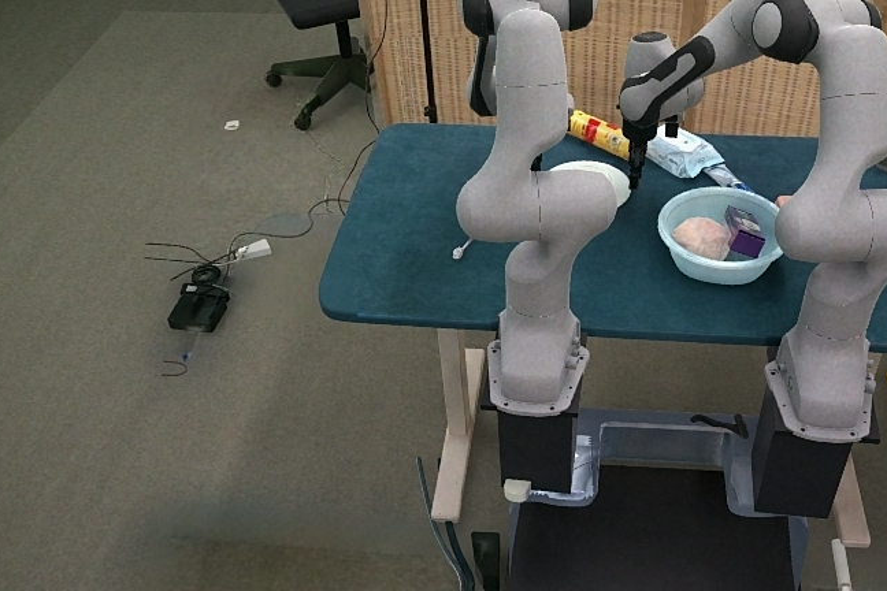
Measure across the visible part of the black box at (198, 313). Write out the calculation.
True size ≈ 15.8 cm
Edge pixels: (171, 310), (222, 316)
Apparent size = √((222 - 171)² + (316 - 310)²) = 51 px
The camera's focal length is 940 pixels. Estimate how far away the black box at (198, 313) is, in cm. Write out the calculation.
Distance = focal length · true size / apparent size = 940 · 15.8 / 51 = 291.2 cm
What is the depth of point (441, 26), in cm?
288.4
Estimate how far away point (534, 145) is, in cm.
142.9
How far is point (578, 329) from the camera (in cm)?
168.6
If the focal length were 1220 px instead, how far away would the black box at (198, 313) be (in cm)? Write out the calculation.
Distance = focal length · true size / apparent size = 1220 · 15.8 / 51 = 378.0 cm
